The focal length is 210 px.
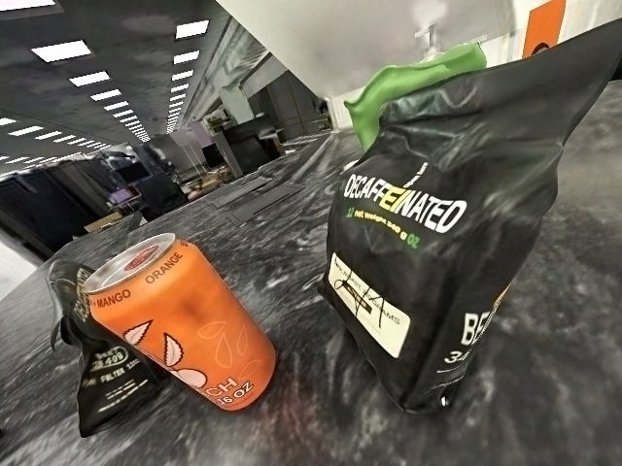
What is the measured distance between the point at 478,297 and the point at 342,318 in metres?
0.12

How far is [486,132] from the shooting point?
0.380 ft

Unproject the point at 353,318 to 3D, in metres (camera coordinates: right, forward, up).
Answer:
(0.034, 0.168, -0.069)

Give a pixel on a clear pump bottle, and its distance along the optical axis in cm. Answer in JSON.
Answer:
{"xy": [431, 51], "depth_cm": 53.2}

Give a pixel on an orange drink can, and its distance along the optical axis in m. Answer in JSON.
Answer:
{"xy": [132, 303], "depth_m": 0.112}

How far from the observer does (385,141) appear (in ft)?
0.58

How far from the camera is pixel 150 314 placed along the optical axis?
11.6cm

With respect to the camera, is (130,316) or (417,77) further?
(417,77)

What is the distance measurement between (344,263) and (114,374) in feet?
0.83

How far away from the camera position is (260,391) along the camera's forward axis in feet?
0.60

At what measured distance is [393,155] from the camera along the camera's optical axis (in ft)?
0.54

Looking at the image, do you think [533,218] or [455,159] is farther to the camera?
[455,159]

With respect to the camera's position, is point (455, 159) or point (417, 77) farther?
point (417, 77)

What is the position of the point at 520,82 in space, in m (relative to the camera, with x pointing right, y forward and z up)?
(0.113, 0.112, 0.082)

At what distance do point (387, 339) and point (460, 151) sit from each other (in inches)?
4.78

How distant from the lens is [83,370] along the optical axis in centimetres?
18.3

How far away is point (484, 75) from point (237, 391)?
27.8 centimetres

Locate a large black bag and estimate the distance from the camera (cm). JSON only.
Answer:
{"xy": [436, 284], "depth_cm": 10.3}

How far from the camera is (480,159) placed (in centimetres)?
10.5

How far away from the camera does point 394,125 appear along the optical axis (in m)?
0.17
